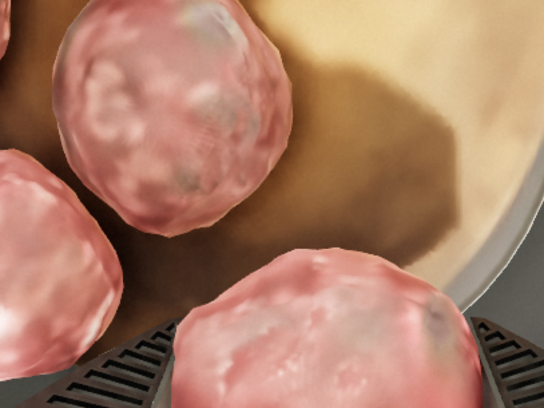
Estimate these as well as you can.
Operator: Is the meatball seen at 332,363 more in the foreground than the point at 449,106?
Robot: yes
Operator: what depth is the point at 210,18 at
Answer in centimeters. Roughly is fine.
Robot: roughly 20 cm
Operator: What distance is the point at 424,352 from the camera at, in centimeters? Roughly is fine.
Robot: roughly 15 cm
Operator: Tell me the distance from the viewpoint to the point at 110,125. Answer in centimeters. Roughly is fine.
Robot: roughly 20 cm
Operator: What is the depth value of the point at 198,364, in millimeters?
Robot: roughly 159 mm
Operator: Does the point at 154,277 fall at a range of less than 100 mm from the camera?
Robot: no
